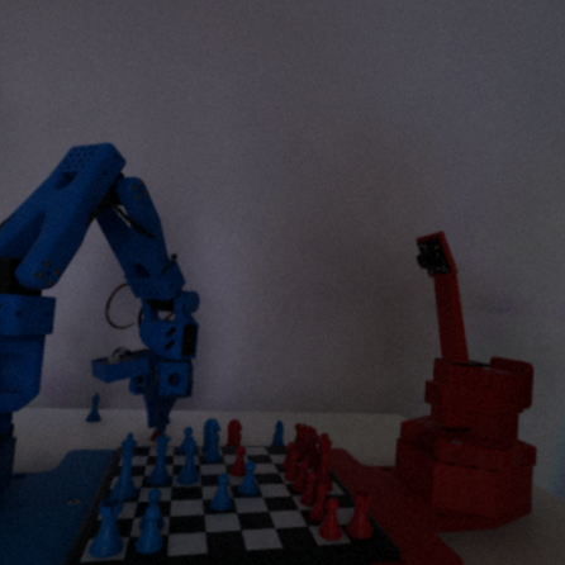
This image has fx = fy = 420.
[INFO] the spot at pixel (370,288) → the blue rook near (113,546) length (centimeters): 52.4
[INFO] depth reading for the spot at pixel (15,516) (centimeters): 27.6
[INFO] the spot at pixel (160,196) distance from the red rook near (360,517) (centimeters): 49.3
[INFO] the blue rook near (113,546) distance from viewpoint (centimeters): 22.9
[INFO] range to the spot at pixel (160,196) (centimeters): 60.8
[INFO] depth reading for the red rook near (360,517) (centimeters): 26.4
